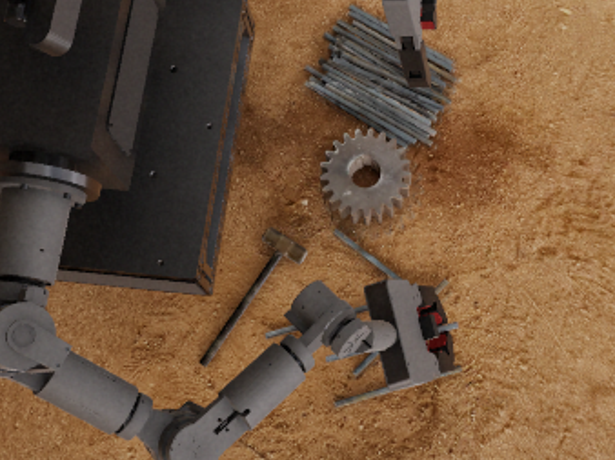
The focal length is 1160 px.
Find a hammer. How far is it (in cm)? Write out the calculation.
Pixel: (288, 250)
Edges: (204, 366), (289, 238)
Span in the image = √((289 - 204)² + (366 - 238)²) = 154 px
Actual span ≈ 28.6 cm
Depth = focal length × actual span / span in the image = 1160 × 28.6 / 154 = 215.4 cm
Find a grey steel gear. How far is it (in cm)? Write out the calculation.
Pixel: (372, 199)
Edges: (318, 177), (411, 177)
Span in the image = 411 - 318 = 93 px
Actual span ≈ 18.1 cm
Depth = focal length × actual span / span in the image = 1160 × 18.1 / 93 = 225.8 cm
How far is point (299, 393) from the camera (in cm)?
219.7
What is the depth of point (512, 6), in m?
2.49
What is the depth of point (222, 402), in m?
1.66
